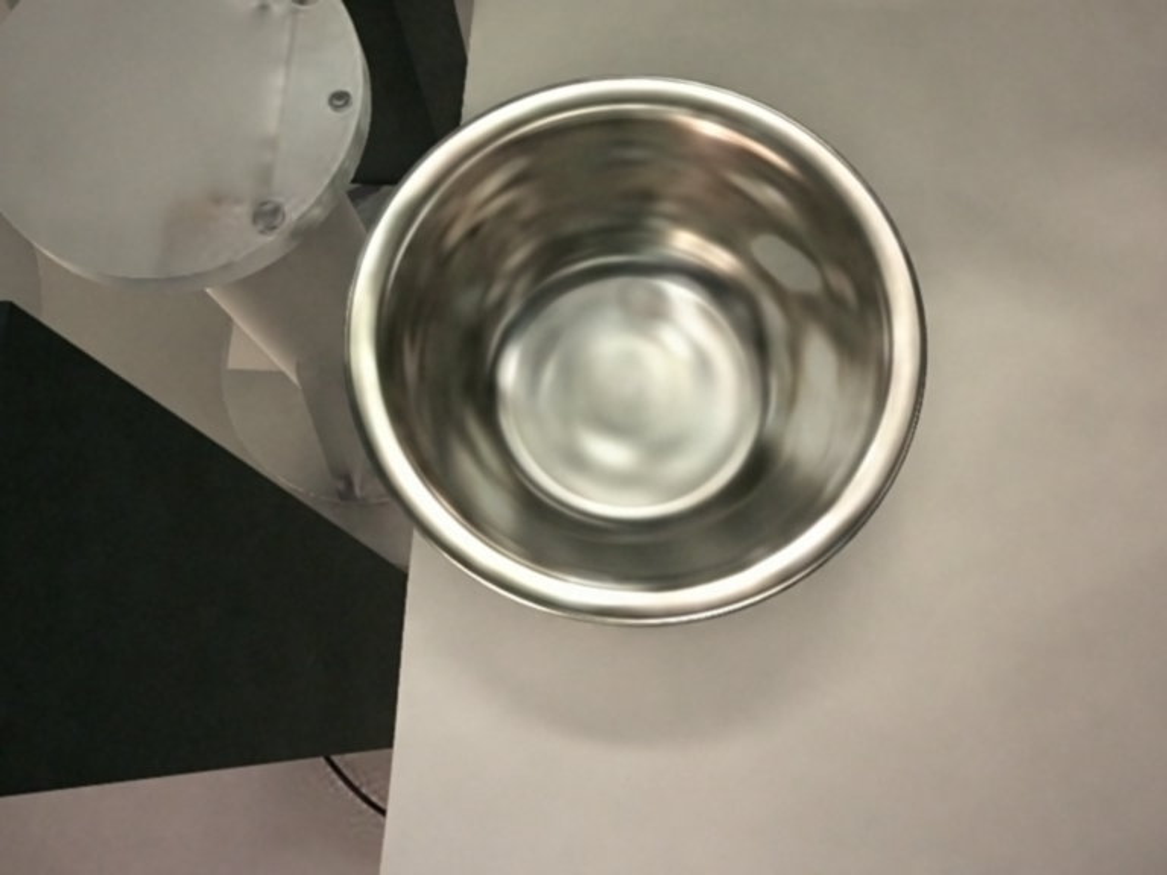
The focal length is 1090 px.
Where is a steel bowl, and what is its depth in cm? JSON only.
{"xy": [538, 415], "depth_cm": 29.8}
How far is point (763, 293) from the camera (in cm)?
29.7
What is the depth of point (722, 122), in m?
0.268
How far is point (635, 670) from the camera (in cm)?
28.1
